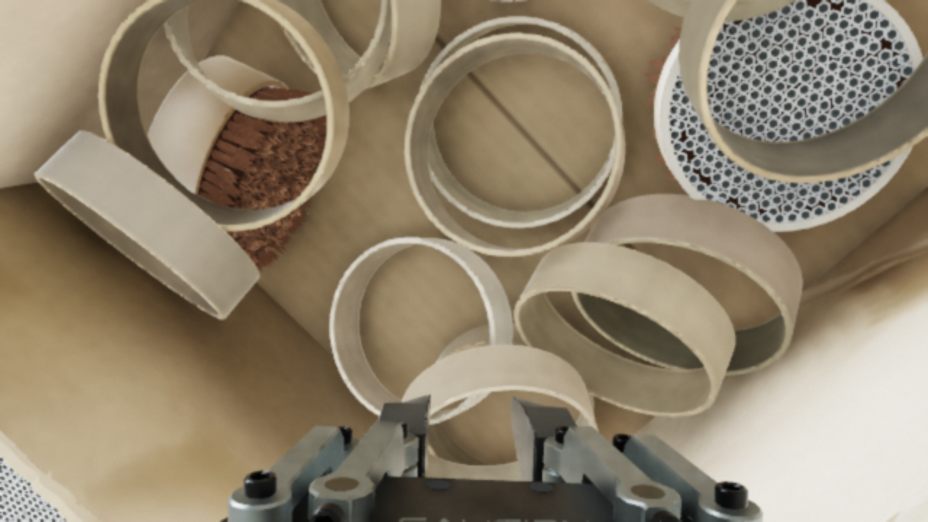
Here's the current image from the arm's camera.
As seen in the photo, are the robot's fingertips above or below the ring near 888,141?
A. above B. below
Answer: B
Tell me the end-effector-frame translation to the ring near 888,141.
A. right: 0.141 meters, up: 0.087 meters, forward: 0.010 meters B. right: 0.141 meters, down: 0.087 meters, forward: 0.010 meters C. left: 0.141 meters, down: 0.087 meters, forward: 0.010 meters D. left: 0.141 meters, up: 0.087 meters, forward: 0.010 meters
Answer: A
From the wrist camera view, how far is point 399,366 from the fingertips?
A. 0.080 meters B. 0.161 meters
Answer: B
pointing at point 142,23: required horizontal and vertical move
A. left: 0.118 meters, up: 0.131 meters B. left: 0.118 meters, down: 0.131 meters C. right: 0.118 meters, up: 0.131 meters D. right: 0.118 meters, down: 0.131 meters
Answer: A
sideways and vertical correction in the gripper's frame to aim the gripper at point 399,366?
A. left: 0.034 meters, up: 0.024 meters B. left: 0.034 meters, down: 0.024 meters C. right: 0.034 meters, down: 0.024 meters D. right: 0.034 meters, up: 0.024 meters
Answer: B
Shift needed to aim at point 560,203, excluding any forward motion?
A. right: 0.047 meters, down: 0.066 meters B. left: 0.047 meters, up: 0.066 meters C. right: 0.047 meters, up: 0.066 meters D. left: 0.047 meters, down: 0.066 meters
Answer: C
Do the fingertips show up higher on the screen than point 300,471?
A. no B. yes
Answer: B
